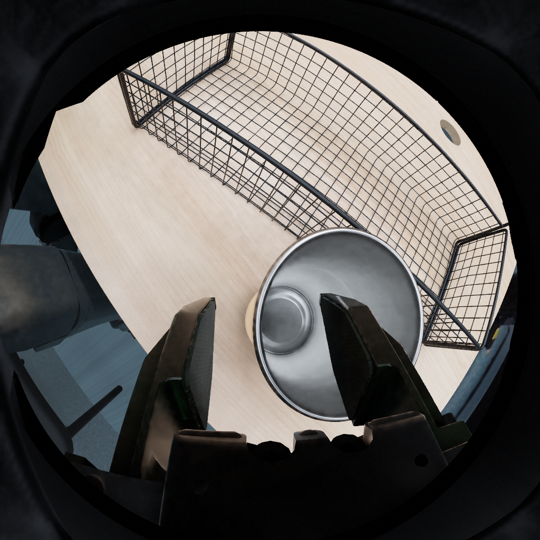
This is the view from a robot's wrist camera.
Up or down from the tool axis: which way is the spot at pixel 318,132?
up

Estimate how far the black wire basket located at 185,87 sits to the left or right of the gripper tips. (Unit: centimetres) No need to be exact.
8 to the left

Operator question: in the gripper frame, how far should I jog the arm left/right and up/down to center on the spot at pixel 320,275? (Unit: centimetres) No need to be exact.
4 to the right and 2 down

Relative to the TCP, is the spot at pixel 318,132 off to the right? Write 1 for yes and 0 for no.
1

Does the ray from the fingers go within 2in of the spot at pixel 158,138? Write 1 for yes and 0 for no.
0

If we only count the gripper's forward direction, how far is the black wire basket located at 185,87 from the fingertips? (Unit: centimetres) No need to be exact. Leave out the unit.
20

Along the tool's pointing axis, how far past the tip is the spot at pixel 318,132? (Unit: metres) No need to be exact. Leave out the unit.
0.19

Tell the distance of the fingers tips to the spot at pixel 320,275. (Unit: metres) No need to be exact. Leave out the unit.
0.07

